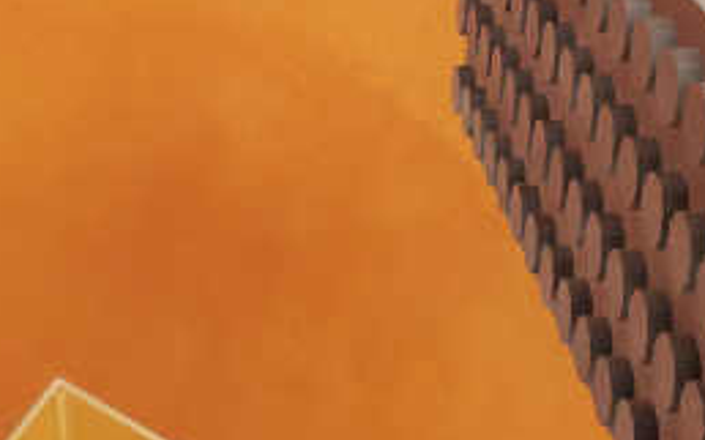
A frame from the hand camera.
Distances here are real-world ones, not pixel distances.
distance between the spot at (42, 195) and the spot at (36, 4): 0.020 m
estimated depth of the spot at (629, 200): 0.081 m
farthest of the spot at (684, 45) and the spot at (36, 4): the spot at (36, 4)
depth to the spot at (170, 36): 0.164 m
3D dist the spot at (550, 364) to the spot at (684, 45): 0.074 m
